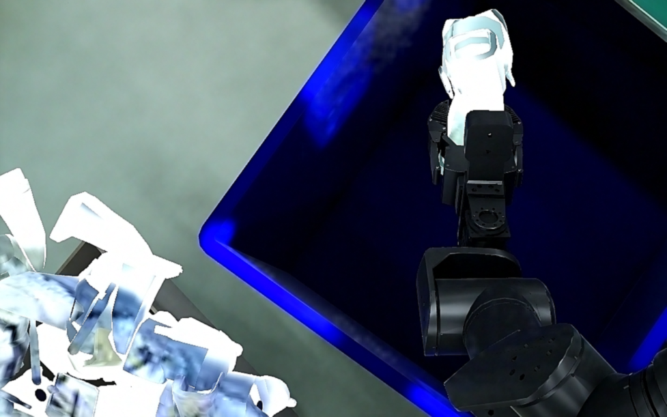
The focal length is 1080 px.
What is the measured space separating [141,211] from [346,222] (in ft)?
1.784

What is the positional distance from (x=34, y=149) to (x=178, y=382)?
773 mm

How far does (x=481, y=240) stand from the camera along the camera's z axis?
110.5 centimetres

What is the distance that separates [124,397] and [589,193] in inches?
27.58

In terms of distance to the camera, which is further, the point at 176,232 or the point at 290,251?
the point at 176,232

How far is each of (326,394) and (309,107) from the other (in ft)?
2.480

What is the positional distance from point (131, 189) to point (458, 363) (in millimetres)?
750

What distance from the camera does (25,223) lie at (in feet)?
4.660

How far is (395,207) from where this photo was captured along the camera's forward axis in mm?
1506

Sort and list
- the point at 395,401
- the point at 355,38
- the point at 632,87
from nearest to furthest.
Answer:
the point at 355,38 < the point at 632,87 < the point at 395,401

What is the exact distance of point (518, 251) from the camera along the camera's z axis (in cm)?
147.3

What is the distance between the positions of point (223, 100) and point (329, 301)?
58.5 cm

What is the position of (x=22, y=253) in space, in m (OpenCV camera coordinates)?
(-0.416, 0.061, 1.443)

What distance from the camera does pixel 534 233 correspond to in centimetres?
147.5

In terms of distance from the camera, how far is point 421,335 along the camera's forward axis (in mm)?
1469

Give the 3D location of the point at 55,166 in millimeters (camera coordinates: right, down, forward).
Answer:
(-505, -76, 1954)

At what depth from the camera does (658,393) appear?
0.742 metres

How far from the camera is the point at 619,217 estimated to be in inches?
57.67

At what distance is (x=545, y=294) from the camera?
105.6 centimetres

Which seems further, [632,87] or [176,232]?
[176,232]

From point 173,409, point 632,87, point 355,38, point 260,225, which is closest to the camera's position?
point 355,38

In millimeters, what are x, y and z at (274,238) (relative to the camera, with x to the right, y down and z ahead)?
(-75, 38, 1364)
